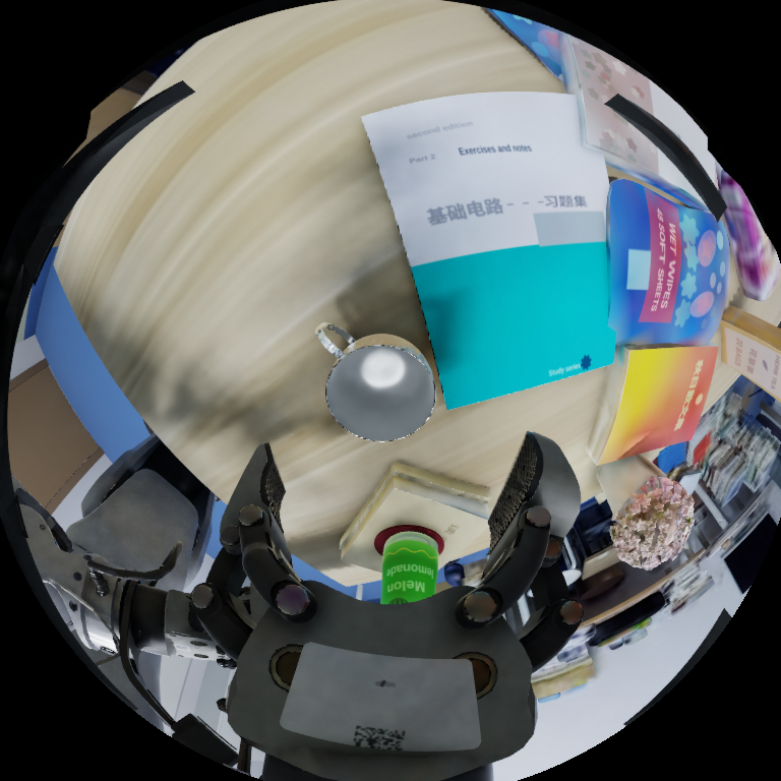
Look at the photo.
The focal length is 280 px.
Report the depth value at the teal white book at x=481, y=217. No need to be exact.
0.17 m
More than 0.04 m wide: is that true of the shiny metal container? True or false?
True
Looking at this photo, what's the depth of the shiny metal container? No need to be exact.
0.25 m
